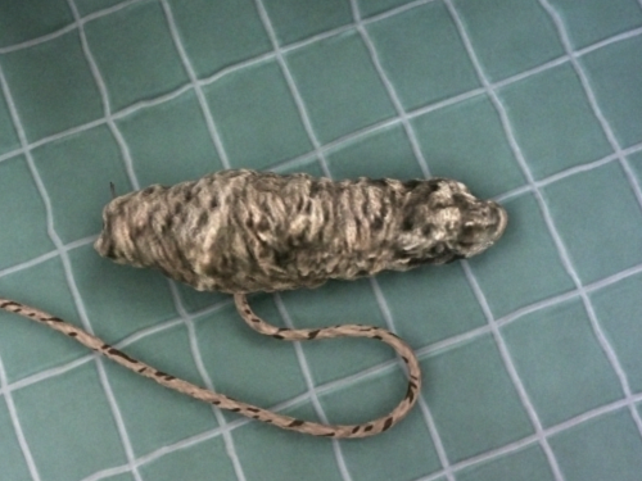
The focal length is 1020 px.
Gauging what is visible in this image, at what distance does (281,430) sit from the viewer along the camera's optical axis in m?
0.400

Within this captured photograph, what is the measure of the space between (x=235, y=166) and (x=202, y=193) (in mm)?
52

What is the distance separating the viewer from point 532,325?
0.406 m

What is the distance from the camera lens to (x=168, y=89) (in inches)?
16.91

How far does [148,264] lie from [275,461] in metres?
0.092

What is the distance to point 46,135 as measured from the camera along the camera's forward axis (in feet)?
1.396

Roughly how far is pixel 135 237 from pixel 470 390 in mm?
144

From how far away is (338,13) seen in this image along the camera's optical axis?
17.13 inches

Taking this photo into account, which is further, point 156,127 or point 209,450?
point 156,127

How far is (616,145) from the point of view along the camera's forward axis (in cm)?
42.1

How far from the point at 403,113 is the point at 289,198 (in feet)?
0.248

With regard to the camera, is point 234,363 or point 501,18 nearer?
point 234,363

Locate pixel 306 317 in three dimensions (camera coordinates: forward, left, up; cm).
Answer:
(40.8, 0.6, -3.1)

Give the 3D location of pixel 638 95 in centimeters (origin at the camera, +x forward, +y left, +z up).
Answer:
(42.5, -13.1, 6.0)

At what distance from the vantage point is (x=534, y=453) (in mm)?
396

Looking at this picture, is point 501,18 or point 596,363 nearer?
point 596,363

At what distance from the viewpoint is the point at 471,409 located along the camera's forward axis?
400 millimetres
